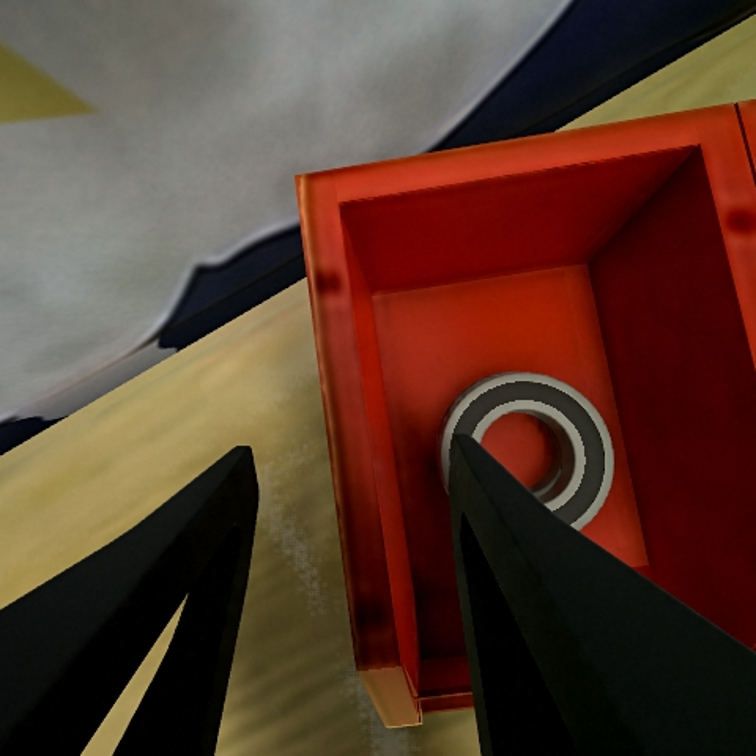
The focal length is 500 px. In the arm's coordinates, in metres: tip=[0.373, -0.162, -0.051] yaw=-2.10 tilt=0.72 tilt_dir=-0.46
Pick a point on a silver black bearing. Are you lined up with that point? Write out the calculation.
Silver black bearing: at (594, 449)
Spot straight below the gripper: (360, 460)
Offset right in the image ≈ 0.070 m
Offset up in the image ≈ 0.001 m
Image right, in the arm's axes = (cos(yaw), sin(yaw)) = (cos(-2.10), sin(-2.10)) = (-0.505, -0.863)
Image up, in the arm's axes = (-sin(yaw), cos(yaw)) = (0.863, -0.505)
Move = offset right × image right + offset up × image up = 0.070 × (-0.505, -0.863) + 0.001 × (0.863, -0.505) = (-0.034, -0.061) m
New position = tip + move = (0.373, -0.162) + (-0.034, -0.061) = (0.339, -0.223) m
Length of the move = √((-0.034)² + (-0.061)²) = 0.070 m
Lined up (within 0.02 m)? 0.070 ≥ 0.02, so no
